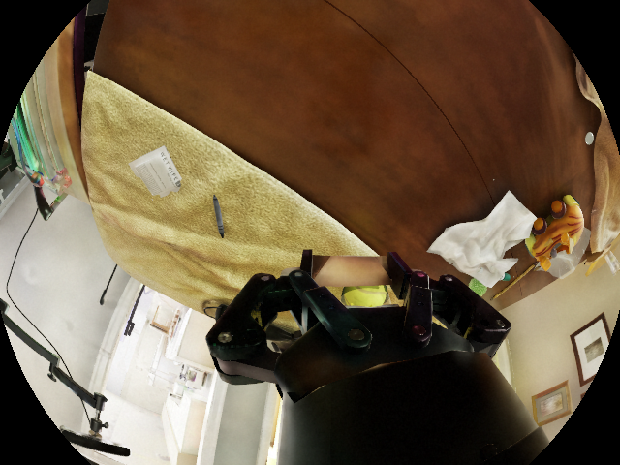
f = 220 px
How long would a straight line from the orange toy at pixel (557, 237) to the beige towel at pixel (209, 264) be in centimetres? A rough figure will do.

approximately 56 cm

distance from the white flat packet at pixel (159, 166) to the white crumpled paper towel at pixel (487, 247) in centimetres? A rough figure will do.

approximately 45 cm

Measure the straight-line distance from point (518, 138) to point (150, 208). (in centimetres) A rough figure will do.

approximately 48 cm

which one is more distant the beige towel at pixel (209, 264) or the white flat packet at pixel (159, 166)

the beige towel

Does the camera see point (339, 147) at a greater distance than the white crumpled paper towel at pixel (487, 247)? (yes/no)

no

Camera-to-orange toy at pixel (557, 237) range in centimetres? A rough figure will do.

approximately 17 cm

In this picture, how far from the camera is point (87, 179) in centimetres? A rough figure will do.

approximately 23 cm

